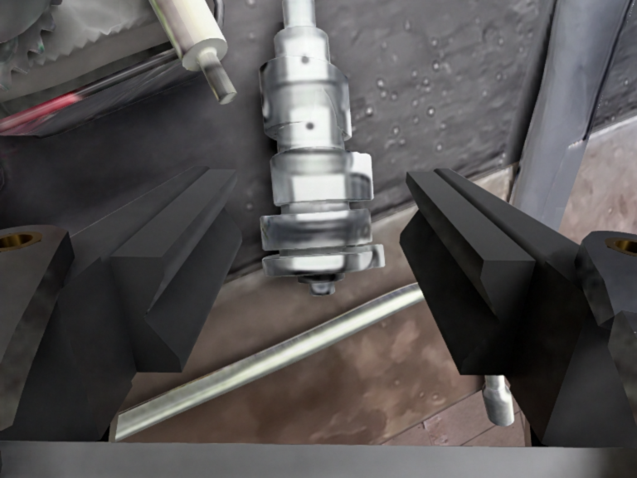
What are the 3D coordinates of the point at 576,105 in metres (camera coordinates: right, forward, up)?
(0.112, 0.165, 0.058)

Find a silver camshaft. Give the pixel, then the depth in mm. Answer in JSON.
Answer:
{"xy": [304, 237], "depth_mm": 109}

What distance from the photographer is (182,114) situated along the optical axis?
0.404 feet

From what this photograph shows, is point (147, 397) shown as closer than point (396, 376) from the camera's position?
Yes

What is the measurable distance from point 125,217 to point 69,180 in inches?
2.70

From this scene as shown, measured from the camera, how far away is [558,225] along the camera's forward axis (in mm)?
174

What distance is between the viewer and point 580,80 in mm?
164

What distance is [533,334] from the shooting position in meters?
0.06

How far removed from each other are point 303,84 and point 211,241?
5.4cm

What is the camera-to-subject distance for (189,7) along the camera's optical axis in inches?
2.84

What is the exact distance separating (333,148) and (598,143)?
139 mm

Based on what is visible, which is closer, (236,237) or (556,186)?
(236,237)

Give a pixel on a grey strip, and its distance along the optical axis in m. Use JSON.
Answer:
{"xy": [567, 98], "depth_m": 0.162}

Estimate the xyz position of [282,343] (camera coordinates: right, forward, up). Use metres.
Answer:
(-0.014, 0.142, -0.039)

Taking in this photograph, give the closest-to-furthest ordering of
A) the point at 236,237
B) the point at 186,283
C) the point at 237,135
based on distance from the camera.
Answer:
the point at 186,283 < the point at 236,237 < the point at 237,135

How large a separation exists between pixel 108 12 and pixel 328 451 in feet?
0.35

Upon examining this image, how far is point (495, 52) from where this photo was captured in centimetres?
15.2

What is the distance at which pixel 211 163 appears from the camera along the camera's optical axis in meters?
0.13

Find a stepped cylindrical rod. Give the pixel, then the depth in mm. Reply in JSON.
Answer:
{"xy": [195, 38], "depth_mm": 72}

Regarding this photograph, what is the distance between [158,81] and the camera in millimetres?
105
